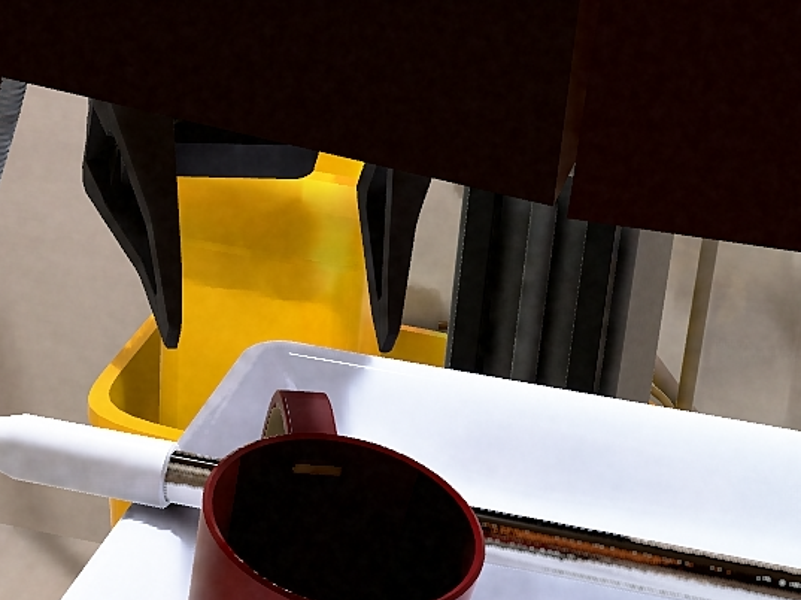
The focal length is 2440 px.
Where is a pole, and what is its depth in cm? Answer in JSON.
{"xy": [756, 597], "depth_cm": 82.9}
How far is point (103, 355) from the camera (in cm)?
247.4
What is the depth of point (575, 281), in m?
1.347
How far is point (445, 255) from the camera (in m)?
2.327
